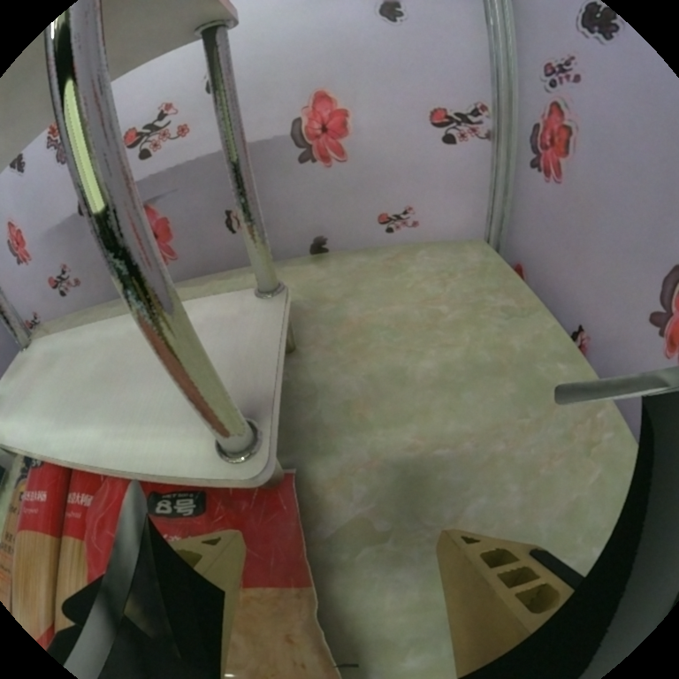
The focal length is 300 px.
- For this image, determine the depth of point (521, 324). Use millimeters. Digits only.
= 310
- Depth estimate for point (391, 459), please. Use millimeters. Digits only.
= 222
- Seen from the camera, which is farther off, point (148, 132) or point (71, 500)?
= point (148, 132)
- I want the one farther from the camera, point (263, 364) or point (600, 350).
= point (600, 350)
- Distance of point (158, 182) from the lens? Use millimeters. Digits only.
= 367
